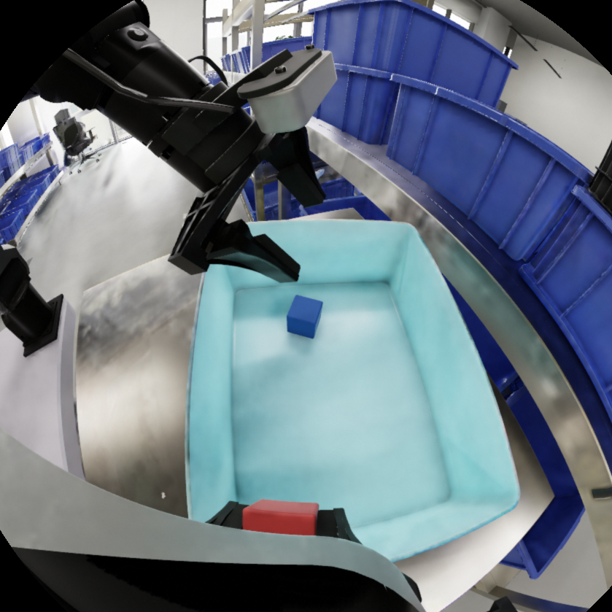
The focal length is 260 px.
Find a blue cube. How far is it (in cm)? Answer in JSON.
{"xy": [307, 318], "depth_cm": 29.0}
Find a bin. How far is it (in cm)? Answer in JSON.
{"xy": [470, 136], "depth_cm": 26.4}
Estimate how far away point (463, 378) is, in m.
0.23
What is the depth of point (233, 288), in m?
0.34
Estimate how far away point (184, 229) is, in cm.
14.1
